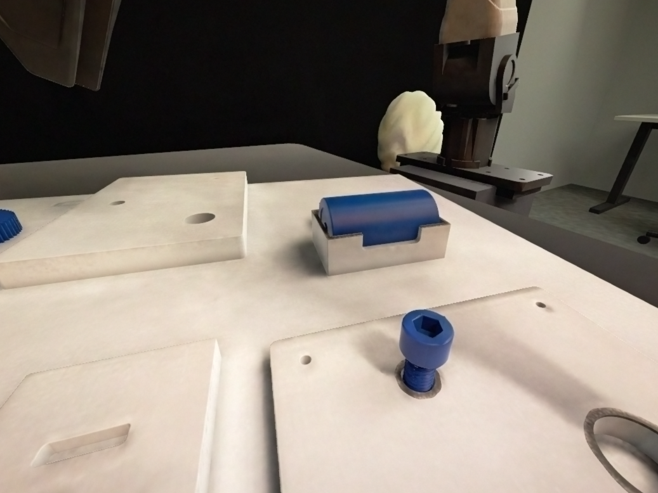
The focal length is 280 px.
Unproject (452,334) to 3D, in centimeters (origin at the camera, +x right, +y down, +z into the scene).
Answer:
(3.0, 2.1, 6.7)

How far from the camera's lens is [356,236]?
0.133 m

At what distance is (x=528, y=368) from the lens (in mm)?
80

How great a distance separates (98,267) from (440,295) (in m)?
0.160

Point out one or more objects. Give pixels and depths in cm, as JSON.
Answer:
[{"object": "large blue cylinder", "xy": [384, 208], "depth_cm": 13.9}]

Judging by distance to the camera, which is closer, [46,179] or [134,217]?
[134,217]

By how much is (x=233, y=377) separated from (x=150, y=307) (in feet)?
0.183

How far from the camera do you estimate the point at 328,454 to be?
63 mm

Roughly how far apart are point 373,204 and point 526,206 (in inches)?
13.36

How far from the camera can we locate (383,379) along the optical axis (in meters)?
0.079

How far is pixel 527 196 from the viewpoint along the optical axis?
0.358 m

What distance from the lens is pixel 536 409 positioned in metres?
0.070

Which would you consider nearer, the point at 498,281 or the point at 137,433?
the point at 137,433

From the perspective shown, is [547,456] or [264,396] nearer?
[547,456]

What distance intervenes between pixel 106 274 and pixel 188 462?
11.5cm

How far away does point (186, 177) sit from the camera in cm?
25.7

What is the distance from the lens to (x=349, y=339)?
9.2 centimetres

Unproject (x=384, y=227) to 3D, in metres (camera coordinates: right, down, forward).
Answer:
(0.029, -0.010, 0.138)
